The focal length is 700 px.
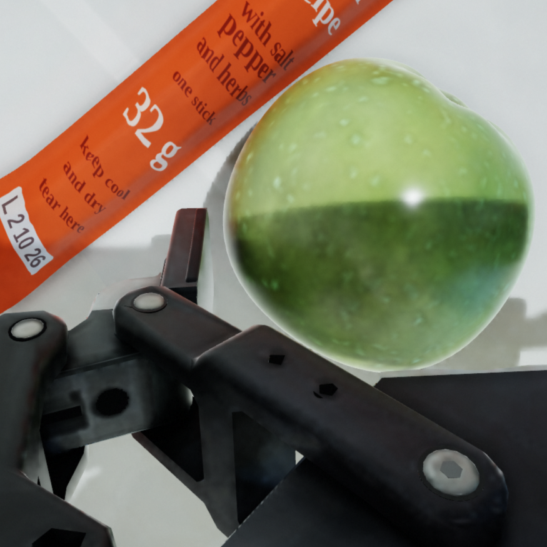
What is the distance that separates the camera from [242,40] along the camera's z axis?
168mm

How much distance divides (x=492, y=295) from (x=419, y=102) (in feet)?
0.14

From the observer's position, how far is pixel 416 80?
0.476 ft

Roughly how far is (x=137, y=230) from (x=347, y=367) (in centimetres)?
8.3

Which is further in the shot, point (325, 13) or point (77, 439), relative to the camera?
point (325, 13)

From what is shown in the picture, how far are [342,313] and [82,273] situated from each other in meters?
0.10

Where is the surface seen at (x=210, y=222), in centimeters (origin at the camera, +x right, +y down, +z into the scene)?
(-1.8, -1.5, 20.6)

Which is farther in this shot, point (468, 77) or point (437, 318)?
point (468, 77)

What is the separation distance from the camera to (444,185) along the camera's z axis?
13.3cm

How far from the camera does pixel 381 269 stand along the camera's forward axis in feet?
0.44

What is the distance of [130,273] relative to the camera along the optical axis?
0.696ft

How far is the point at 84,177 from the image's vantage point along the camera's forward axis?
182 millimetres

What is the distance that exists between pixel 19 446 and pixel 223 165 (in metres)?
0.12

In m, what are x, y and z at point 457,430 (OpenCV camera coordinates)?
(0.024, 0.020, 0.091)

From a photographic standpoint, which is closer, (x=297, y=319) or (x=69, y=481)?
(x=69, y=481)

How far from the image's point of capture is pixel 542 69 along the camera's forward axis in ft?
0.63

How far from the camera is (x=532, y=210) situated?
0.494ft
